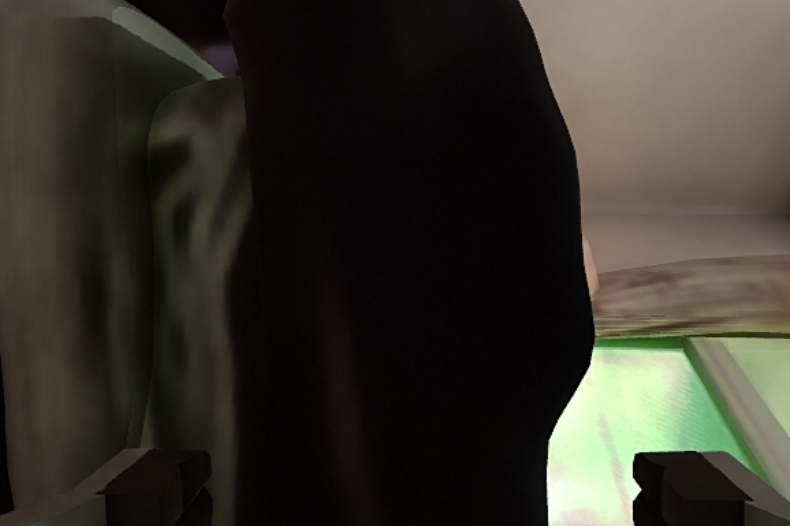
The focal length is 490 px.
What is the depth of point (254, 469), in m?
0.133
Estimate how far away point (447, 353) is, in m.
0.083
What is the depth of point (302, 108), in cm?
8.7
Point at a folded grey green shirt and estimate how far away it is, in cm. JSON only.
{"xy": [63, 279], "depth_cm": 11.2}
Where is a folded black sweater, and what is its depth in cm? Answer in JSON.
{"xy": [416, 454], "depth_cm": 8.8}
